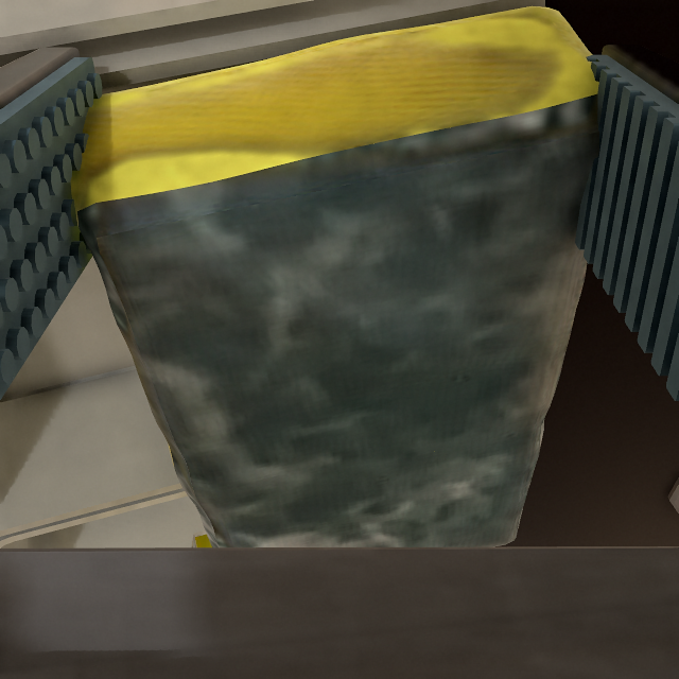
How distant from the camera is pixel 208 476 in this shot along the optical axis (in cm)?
13.1

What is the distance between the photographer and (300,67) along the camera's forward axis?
4.05 inches

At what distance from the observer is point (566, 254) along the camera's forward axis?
0.11 meters

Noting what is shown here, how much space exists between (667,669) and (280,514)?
128 mm

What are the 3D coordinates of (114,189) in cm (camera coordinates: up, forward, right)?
(1.7, 9.2, -2.6)

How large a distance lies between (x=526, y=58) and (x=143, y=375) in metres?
0.07

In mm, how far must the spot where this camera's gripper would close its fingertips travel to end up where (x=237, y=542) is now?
80

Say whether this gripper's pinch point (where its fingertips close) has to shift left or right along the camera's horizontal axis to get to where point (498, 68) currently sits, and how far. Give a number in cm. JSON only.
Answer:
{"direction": "right", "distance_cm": 1.9}

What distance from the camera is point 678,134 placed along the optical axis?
75mm

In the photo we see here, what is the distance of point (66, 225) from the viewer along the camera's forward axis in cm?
9.0

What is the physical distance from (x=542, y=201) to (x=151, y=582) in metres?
0.09

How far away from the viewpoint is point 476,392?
133 mm

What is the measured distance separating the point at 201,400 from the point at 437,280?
0.124ft

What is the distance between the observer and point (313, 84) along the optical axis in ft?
0.33

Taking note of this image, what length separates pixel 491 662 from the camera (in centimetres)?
2.3

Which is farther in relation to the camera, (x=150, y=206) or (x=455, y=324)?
(x=455, y=324)

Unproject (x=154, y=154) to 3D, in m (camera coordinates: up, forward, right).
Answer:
(0.022, 0.095, -0.022)

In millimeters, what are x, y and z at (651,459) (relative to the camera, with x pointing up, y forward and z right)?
(-47, 316, 121)

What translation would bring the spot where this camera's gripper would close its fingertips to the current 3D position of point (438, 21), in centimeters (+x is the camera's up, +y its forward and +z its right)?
(1.8, 0.7, 1.4)

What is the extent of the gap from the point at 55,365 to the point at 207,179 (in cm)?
12.4

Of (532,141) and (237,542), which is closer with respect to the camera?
(532,141)

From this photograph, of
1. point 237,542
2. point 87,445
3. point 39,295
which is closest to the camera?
point 39,295

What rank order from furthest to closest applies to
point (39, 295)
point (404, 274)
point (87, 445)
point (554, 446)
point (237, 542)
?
point (554, 446) → point (87, 445) → point (237, 542) → point (404, 274) → point (39, 295)

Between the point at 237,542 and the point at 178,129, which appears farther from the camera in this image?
the point at 237,542

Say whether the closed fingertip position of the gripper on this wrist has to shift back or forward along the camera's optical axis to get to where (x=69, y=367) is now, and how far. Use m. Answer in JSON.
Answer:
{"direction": "forward", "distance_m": 0.092}

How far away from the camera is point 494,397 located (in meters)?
0.13

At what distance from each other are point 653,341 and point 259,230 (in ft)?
0.15
